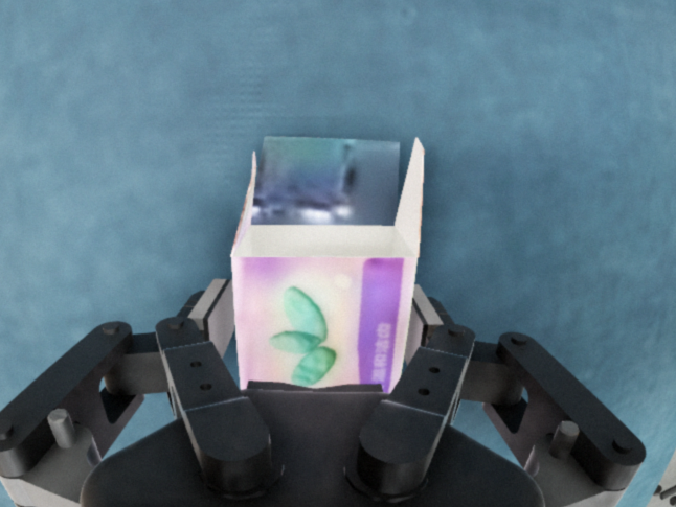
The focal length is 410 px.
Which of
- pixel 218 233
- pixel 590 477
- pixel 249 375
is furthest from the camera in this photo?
pixel 218 233

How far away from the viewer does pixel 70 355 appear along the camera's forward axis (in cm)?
8.6

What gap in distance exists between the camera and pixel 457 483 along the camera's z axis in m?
0.060

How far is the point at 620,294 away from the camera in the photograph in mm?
177

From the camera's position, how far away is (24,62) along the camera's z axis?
129 millimetres

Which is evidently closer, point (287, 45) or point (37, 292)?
point (287, 45)

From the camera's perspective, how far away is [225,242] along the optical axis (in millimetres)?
159

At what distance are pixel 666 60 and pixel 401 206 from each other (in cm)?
16.4

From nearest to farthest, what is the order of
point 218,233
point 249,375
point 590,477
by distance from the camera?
point 590,477 → point 249,375 → point 218,233

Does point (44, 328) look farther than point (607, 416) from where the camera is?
Yes

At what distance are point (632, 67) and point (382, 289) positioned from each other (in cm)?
16.2

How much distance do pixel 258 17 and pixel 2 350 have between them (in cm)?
22.0

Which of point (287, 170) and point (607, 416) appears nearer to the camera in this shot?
point (607, 416)

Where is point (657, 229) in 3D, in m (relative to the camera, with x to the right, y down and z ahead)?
(0.169, -0.012, 0.168)

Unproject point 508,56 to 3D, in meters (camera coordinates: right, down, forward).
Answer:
(0.070, -0.080, 0.142)

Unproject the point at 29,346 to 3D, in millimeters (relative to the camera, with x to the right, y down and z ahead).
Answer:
(-165, 51, 170)

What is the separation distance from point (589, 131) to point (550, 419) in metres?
0.133

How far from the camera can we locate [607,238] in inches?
6.60

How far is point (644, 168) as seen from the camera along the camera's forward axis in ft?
0.518

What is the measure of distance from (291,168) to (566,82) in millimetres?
124

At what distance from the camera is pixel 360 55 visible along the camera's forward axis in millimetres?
141

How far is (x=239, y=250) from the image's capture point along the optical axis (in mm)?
132

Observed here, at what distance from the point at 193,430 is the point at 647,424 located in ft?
0.991
